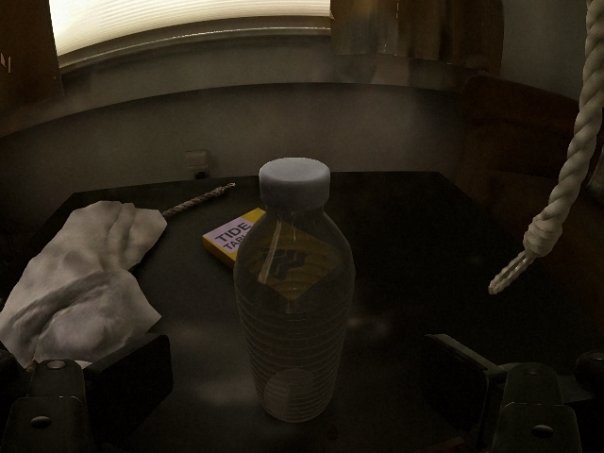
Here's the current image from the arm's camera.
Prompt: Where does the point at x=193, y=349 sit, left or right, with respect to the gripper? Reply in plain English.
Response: The point at x=193, y=349 lies to the gripper's left.

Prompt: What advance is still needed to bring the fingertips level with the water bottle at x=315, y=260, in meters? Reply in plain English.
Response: Counting only the direction the gripper points, the water bottle at x=315, y=260 is ahead of the jaw tips by 0.023 meters.

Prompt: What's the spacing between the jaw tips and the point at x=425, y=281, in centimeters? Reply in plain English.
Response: From the end effector fingertips to the point at x=425, y=281 it is 30.0 centimeters.

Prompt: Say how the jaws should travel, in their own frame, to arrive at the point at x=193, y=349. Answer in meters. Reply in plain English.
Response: Using the gripper's own axes, the move from the fingertips to the point at x=193, y=349 is 0.105 meters to the left, 0.064 meters down and 0.172 meters forward.

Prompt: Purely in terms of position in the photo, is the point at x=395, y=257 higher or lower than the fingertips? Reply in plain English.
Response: The point at x=395, y=257 is higher in the photo.

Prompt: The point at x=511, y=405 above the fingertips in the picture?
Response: No.

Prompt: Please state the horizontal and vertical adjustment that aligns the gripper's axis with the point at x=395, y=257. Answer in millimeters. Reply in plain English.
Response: The in-plane displacement from the gripper axis to the point at x=395, y=257 amounts to 132 millimeters to the right and 25 millimeters up.

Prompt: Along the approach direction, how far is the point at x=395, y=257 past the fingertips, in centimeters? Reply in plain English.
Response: The forward offset of the point at x=395, y=257 from the gripper's fingertips along the tool axis is 29.6 centimeters.

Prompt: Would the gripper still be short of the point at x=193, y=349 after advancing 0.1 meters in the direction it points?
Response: Yes

